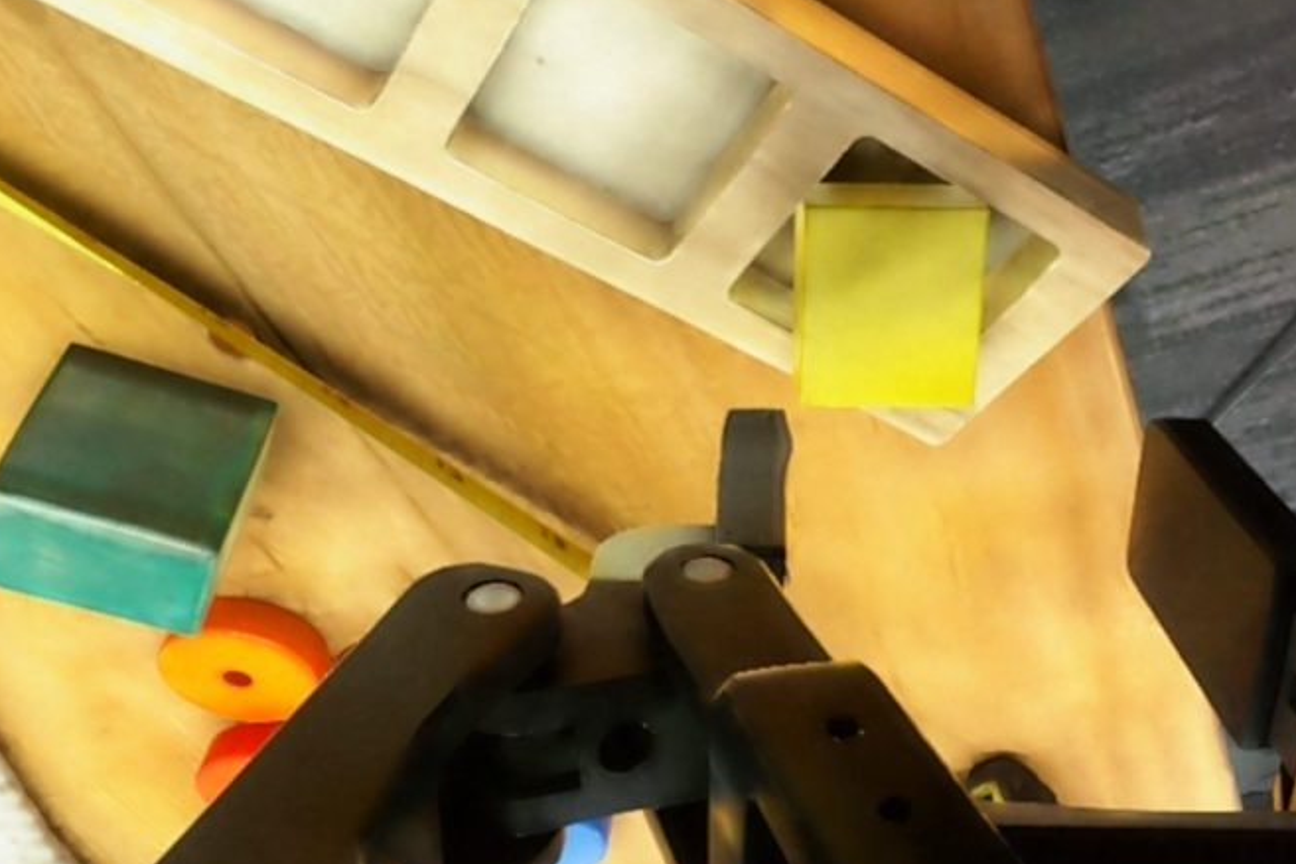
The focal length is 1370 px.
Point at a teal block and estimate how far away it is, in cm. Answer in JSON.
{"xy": [129, 464], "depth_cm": 24.2}
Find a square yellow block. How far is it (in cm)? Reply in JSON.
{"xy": [872, 334], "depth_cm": 21.2}
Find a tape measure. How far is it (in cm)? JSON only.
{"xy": [541, 537], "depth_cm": 26.7}
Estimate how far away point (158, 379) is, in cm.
25.7
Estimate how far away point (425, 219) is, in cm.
23.3
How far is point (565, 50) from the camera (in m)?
0.21
